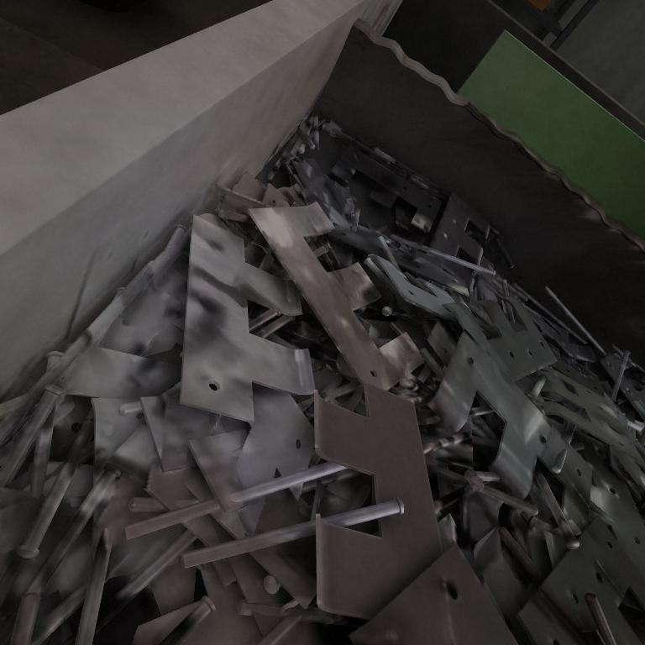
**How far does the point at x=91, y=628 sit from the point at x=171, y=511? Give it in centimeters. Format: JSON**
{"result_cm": 3.3}

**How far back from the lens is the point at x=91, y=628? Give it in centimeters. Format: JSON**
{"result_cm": 11.5}

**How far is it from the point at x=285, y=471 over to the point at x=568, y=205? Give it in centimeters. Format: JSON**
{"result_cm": 37.6}

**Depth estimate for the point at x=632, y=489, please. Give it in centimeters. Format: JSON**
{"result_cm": 26.6}

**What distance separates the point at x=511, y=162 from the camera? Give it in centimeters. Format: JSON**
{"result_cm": 41.0}

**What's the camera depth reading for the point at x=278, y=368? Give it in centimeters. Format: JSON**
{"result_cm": 18.2}

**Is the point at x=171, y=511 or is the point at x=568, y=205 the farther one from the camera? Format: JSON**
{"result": "point at x=568, y=205"}

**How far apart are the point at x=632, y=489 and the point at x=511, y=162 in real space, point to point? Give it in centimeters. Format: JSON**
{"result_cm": 26.8}

